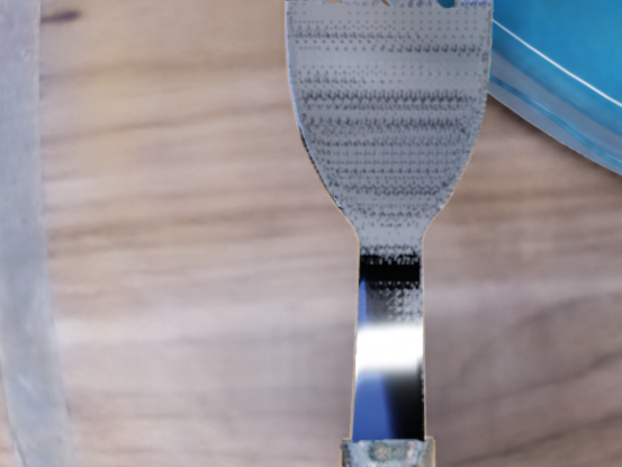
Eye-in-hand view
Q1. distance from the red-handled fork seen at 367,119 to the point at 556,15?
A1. Roughly 56mm.

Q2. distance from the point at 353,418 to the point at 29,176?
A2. Roughly 120mm.

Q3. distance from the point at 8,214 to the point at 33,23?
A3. Roughly 52mm.

